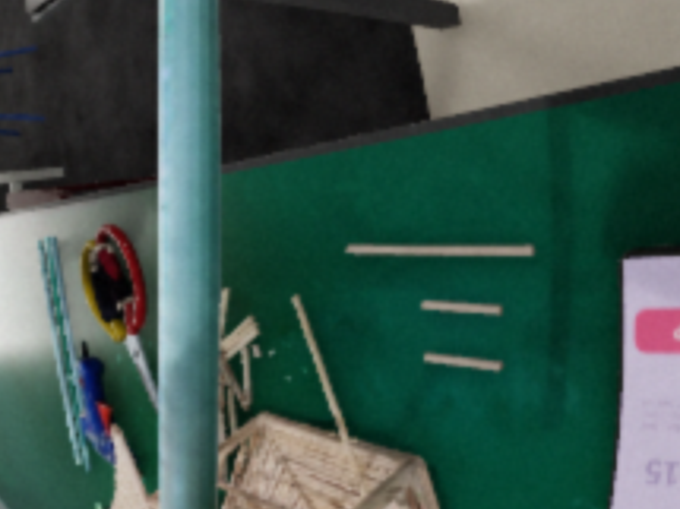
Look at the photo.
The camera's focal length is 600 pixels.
Checking: how far is the light blue glue stick near (x=178, y=33) from my camera right now?
Roughly 0.064 m
What depth does the camera see the blue hot glue gun near (x=102, y=441) at?
Roughly 0.582 m
What is the depth value of the spot at (x=422, y=33)?
Roughly 1.118 m
Distance of the spot at (x=175, y=491) from the lens?
Roughly 0.069 m
Which is nearer to the camera, would you say: the spot at (x=447, y=301) or the spot at (x=283, y=49)?
The spot at (x=447, y=301)
Compute the depth of the spot at (x=45, y=7) in camera coordinates.
Roughly 0.545 m
I want the one farther from the camera, the spot at (x=245, y=14) or the spot at (x=457, y=80).
The spot at (x=245, y=14)
